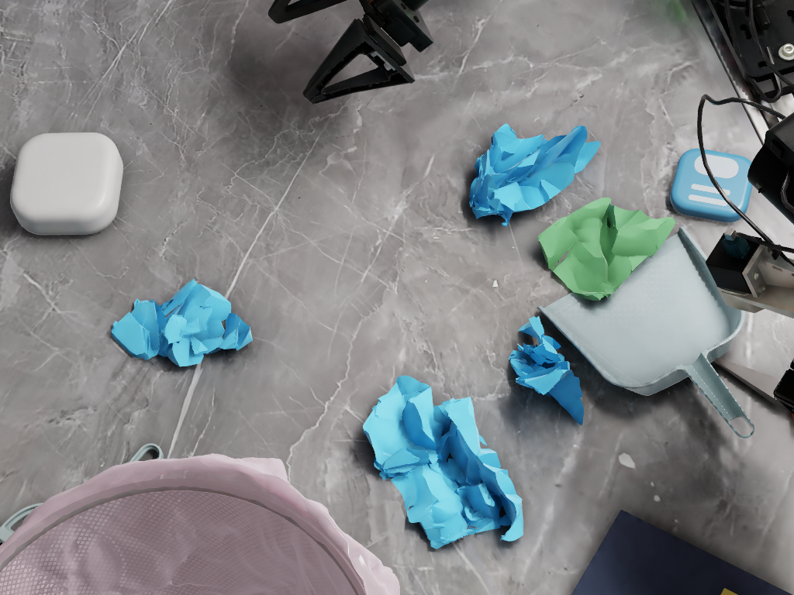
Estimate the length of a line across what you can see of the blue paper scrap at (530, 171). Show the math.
True size ≈ 6.9 cm
Opposite edges: (495, 131), (552, 196)
Size in pixels = √((552 − 495)² + (196 − 131)²) = 86 px
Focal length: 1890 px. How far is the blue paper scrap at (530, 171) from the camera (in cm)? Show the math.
Depth = focal length × true size / size in pixels = 1890 × 6.9 / 86 = 151.6 cm
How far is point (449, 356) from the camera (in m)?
1.42
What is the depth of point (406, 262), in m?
1.47
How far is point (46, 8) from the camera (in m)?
1.63
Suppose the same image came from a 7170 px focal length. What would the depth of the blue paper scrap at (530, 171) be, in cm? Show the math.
Depth = focal length × true size / size in pixels = 7170 × 6.9 / 86 = 575.3 cm
